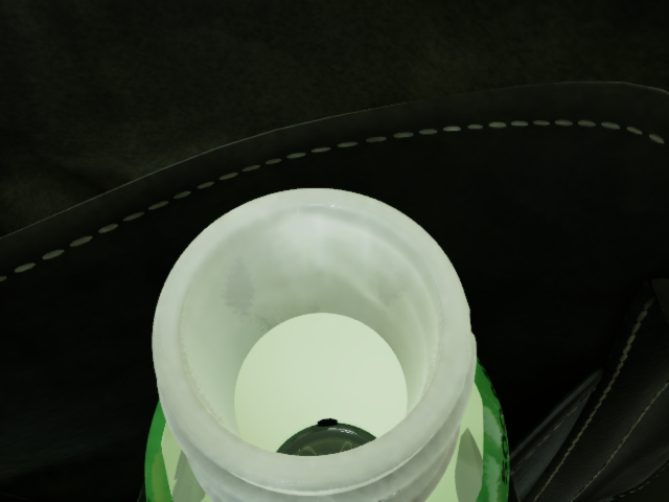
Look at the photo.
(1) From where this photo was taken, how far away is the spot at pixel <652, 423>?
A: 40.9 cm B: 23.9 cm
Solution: B: 23.9 cm
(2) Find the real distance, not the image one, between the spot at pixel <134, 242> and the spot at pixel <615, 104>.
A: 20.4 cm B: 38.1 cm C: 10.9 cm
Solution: C: 10.9 cm
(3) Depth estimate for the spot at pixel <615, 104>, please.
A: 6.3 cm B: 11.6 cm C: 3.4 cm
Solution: B: 11.6 cm
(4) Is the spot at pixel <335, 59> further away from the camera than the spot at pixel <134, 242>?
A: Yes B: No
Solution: A: Yes
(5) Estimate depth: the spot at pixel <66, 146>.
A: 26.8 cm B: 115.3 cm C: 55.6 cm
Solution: A: 26.8 cm
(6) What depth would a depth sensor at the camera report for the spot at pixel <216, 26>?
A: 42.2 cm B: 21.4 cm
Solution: B: 21.4 cm
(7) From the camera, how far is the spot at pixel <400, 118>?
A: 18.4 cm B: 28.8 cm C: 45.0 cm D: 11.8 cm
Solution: D: 11.8 cm
